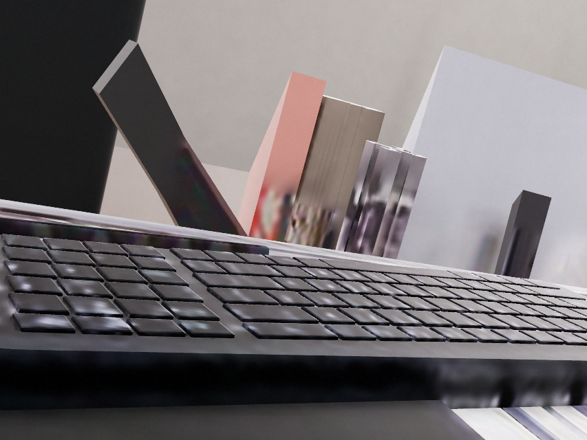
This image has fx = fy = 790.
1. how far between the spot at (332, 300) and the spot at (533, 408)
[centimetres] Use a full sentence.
The vector from the spot at (332, 300) to the spot at (533, 408) has a length of 8.6 centimetres.
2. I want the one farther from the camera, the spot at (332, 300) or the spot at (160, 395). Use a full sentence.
In this photo, of the spot at (332, 300) and the spot at (160, 395), the more distant one is the spot at (332, 300).
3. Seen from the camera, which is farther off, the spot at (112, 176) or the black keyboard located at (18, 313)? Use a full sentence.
Between the spot at (112, 176) and the black keyboard located at (18, 313), the greater distance from the camera belongs to the spot at (112, 176).
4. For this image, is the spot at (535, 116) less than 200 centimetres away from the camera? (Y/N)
Y
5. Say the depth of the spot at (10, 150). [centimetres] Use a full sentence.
The spot at (10, 150) has a depth from the camera of 69.1 centimetres.
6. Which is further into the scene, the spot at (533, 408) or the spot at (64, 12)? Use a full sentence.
Of the spot at (533, 408) and the spot at (64, 12), the one farther from the camera is the spot at (64, 12).
